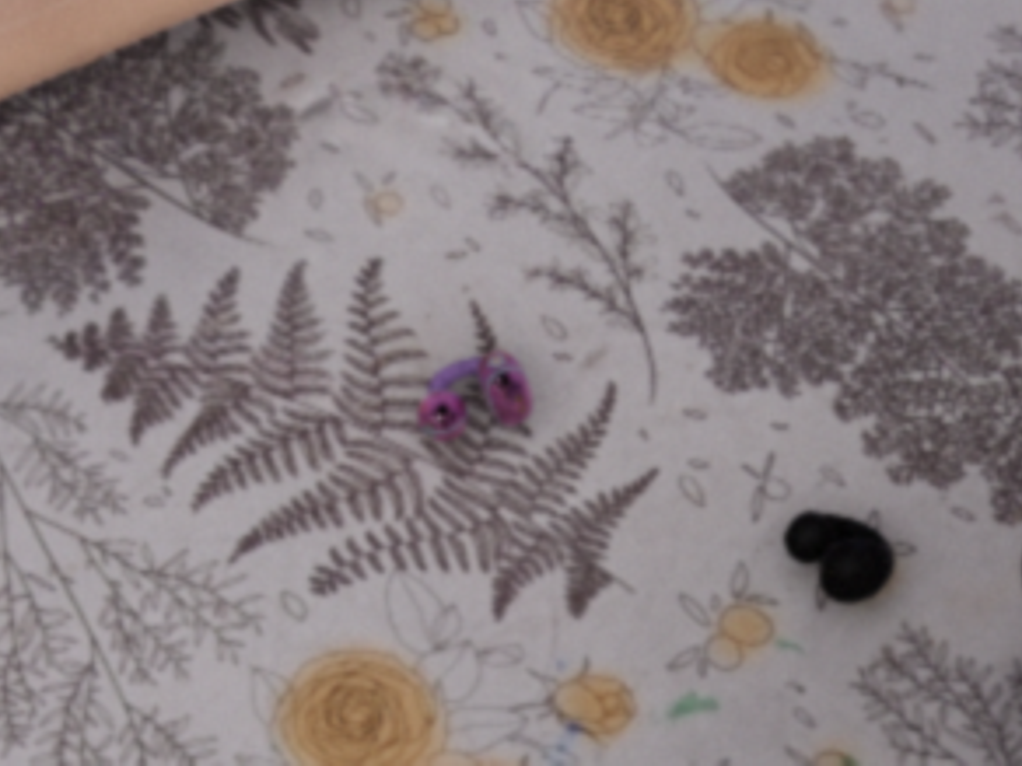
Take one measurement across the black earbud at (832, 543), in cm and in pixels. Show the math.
Real span ≈ 2.7 cm
Opposite edges: (801, 512), (879, 590)
Span in pixels = sqrt((879 - 801)^2 + (590 - 512)^2) = 110 px
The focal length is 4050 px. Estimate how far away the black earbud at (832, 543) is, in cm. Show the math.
Distance = focal length * real span / span in pixels = 4050 * 2.7 / 110 = 99.4 cm
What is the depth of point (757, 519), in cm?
101.4
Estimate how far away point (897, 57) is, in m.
1.107
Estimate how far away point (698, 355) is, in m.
1.047
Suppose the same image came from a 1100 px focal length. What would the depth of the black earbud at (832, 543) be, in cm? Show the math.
Distance = focal length * real span / span in pixels = 1100 * 2.7 / 110 = 27.0 cm
